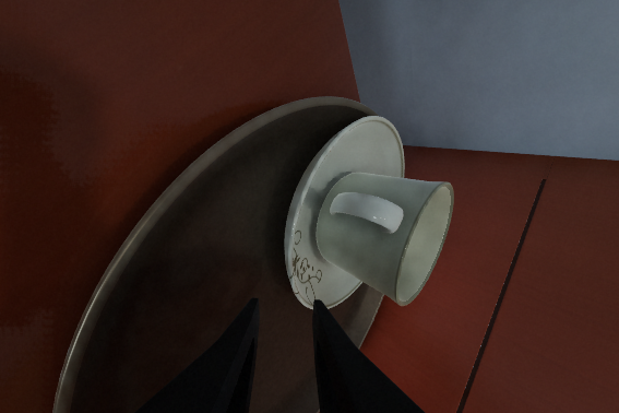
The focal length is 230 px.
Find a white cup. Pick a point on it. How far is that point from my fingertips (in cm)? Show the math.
Where the fingertips would meet: at (285, 310), depth ≈ 10.1 cm
White cup: at (376, 215), depth ≈ 9.4 cm
Forward = object depth − fingertip depth = 9.4 − 10.1 = -0.7 cm
Right of the fingertips ≈ 3.7 cm
Down from the fingertips ≈ -4.2 cm
Straight-line distance = √(forward² + right² + down²) = √((-0.7)² + 3.7² + (-4.2)²) = 5.6 cm
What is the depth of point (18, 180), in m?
0.066
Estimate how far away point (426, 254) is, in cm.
15.6
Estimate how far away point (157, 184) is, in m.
0.091
